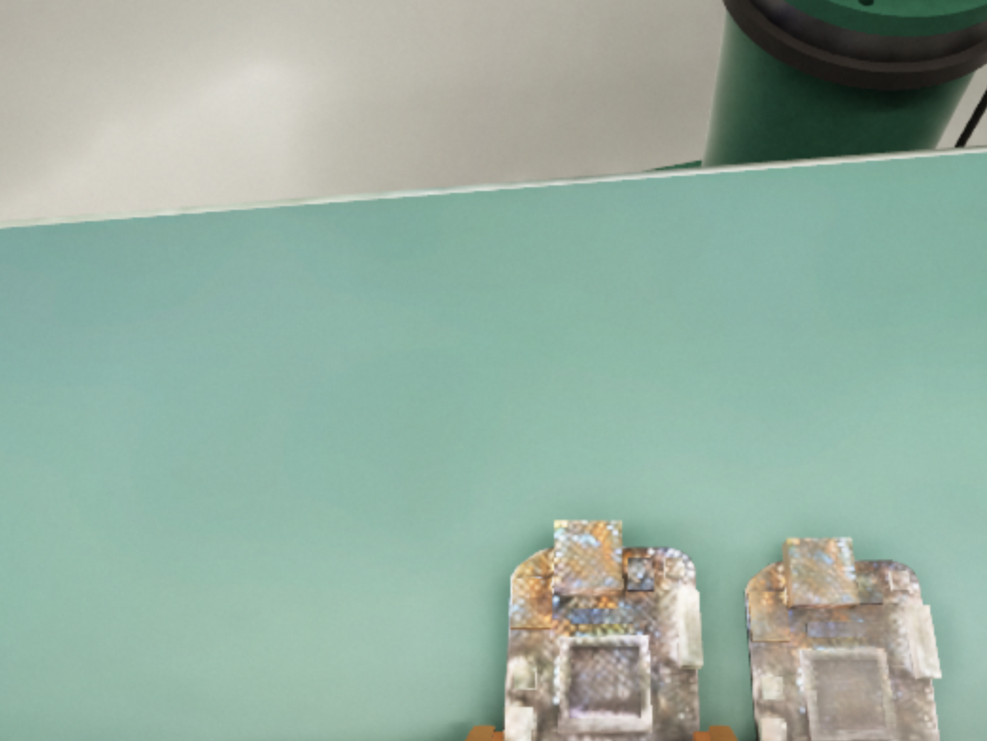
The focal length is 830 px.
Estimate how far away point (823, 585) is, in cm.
18.1
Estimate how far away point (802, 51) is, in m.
0.363
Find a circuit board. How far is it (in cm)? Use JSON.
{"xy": [570, 677], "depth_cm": 16.5}
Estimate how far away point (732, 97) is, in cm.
43.3
